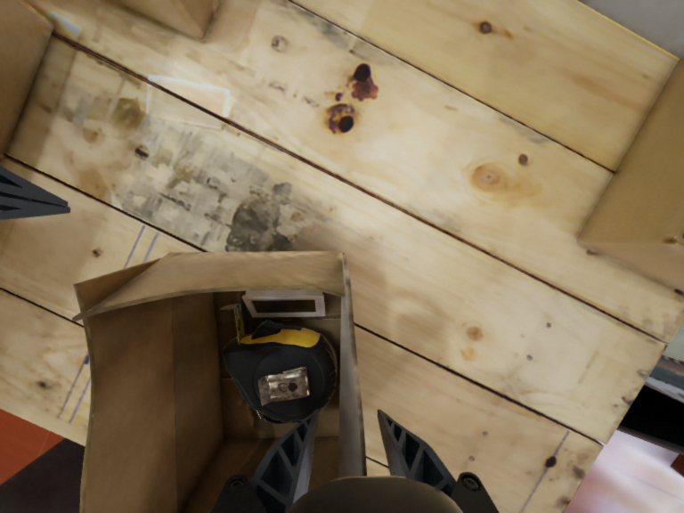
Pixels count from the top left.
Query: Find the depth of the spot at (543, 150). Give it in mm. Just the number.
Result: 212
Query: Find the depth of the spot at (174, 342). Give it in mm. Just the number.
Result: 158
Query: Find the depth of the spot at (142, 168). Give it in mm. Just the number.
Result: 212
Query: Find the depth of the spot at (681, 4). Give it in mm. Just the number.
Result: 182
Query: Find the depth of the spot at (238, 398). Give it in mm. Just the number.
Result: 223
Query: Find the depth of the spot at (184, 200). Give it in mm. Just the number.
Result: 214
